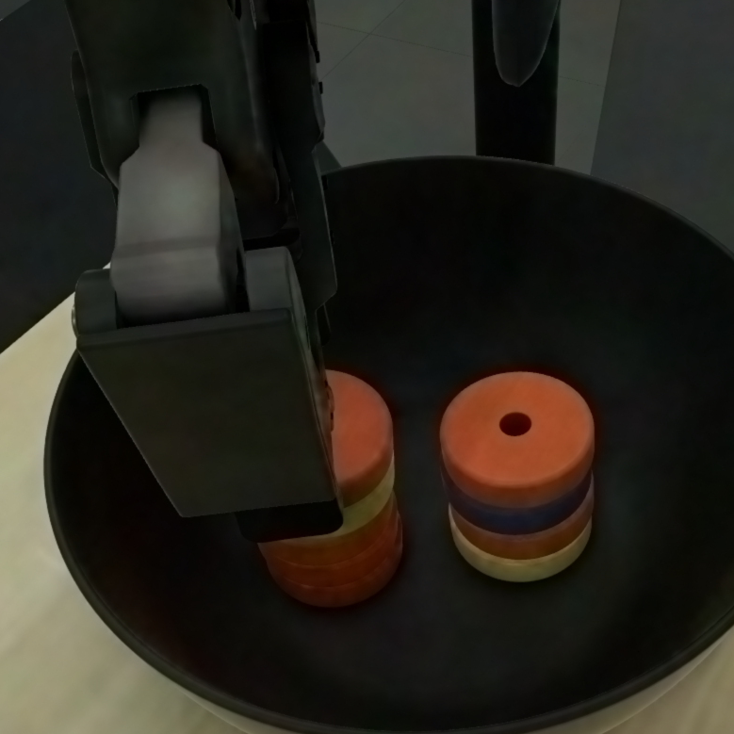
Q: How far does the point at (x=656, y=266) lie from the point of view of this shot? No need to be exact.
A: roughly 28 centimeters
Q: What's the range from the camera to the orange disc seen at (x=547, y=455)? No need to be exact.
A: roughly 24 centimeters
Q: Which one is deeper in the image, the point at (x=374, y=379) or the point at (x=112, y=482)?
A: the point at (x=374, y=379)
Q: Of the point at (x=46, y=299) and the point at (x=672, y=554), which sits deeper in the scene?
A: the point at (x=46, y=299)
